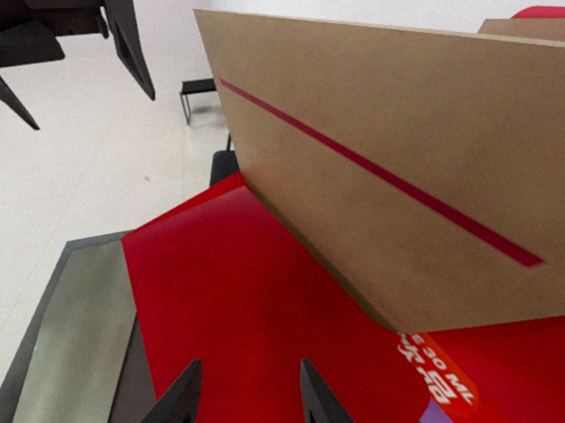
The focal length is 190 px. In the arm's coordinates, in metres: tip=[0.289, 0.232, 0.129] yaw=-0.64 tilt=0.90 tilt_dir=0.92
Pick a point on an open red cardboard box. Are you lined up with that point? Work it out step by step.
Open red cardboard box: at (560, 14)
Going straight down, the gripper lands at: (252, 372)
Error right in the image ≈ 0.221 m
Error up in the image ≈ 0.194 m
Image right, in the arm's axes = (cos(yaw), sin(yaw)) = (cos(-0.64), sin(-0.64)) = (0.802, -0.597)
Image up, in the arm's axes = (-sin(yaw), cos(yaw)) = (0.597, 0.802)
Move = error right * image right + error up * image up = 0.221 * (0.802, -0.597) + 0.194 * (0.597, 0.802) = (0.293, 0.024) m
New position = tip + move = (0.289, 0.232) + (0.293, 0.024) = (0.582, 0.256) m
Distance to move = sqrt(0.293^2 + 0.024^2) = 0.294 m
Lined up (within 0.02 m)? 0.294 >= 0.02, so no
